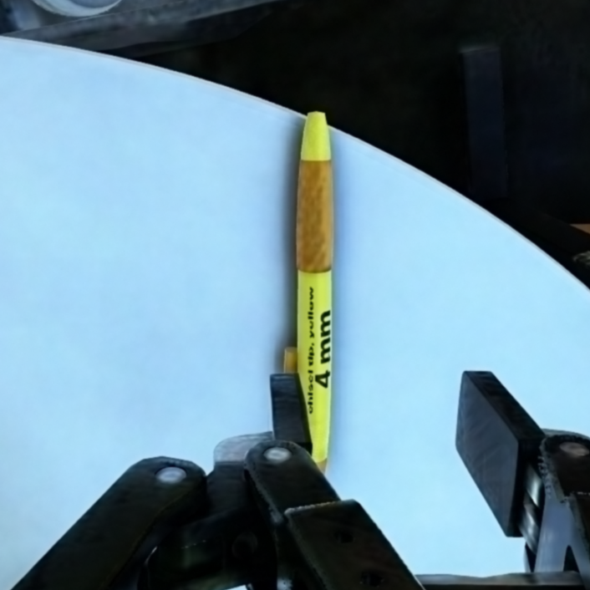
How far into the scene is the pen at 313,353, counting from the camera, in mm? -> Approximately 231 mm.
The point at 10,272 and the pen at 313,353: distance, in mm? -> Approximately 105 mm.
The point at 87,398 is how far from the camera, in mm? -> Approximately 243 mm.
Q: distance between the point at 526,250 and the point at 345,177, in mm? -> Approximately 69 mm.
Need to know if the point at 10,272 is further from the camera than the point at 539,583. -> Yep.
